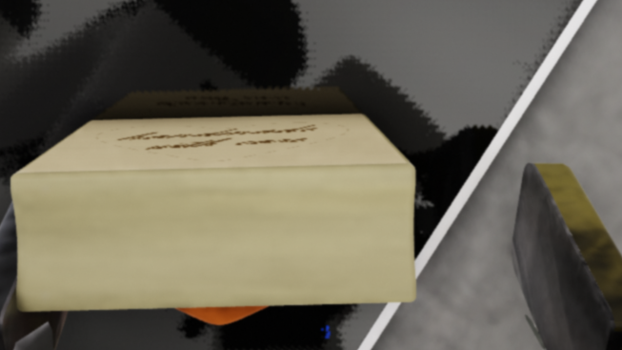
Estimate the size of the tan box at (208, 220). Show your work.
Physical size: about 5.2 cm
Endpoints: (16, 225), (413, 216)
Apparent size = sqrt((413 - 16)^2 + (225 - 216)^2) = 397 px
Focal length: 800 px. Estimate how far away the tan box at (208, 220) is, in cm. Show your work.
Distance from the camera = focal length * physical size / apparent size = 800 * 5.2 / 397 = 10.5 cm
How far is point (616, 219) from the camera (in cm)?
17.3
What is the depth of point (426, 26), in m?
0.149
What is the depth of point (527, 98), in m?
0.151
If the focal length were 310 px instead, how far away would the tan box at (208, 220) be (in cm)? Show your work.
Distance from the camera = focal length * physical size / apparent size = 310 * 5.2 / 397 = 4.1 cm
